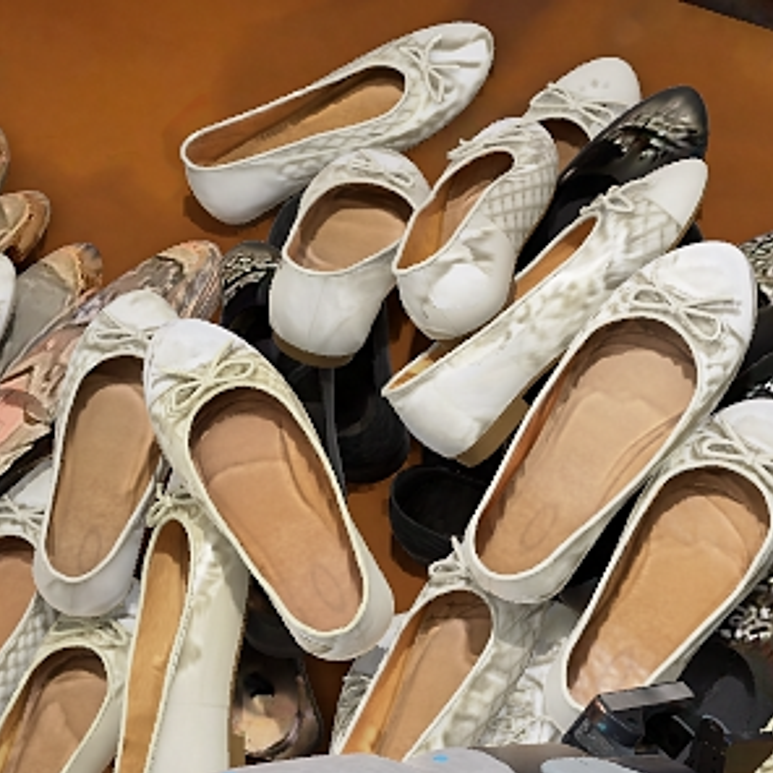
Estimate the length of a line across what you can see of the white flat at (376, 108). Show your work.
Physical span ≈ 23.8 cm
Endpoints: (193, 193), (493, 55)
Span in the image = √((493 - 193)² + (193 - 55)²) = 330 px
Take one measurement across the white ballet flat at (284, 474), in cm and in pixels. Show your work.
Physical span ≈ 7.7 cm
Endpoints: (214, 522), (323, 449)
Span in the image = √((323 - 214)² + (522 - 449)²) = 131 px
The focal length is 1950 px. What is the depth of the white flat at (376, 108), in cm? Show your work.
Depth = focal length × physical span / span in the image = 1950 × 23.8 / 330 = 140.6 cm
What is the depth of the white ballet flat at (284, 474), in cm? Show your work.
Depth = focal length × physical span / span in the image = 1950 × 7.7 / 131 = 114.6 cm
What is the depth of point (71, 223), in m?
1.44
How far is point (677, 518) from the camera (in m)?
1.12
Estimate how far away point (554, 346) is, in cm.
115.7
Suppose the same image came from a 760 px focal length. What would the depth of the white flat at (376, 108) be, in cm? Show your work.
Depth = focal length × physical span / span in the image = 760 × 23.8 / 330 = 54.8 cm
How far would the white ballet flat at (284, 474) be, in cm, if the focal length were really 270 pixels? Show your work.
Depth = focal length × physical span / span in the image = 270 × 7.7 / 131 = 15.9 cm
